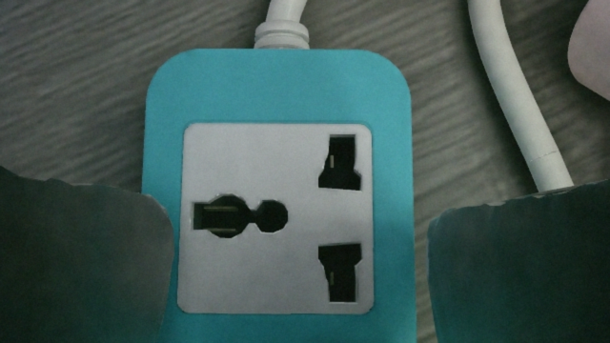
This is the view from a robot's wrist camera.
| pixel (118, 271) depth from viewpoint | 75 mm |
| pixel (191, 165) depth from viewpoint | 115 mm |
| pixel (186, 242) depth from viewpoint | 113 mm |
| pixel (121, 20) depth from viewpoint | 153 mm |
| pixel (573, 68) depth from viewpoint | 141 mm |
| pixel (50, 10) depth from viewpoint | 154 mm |
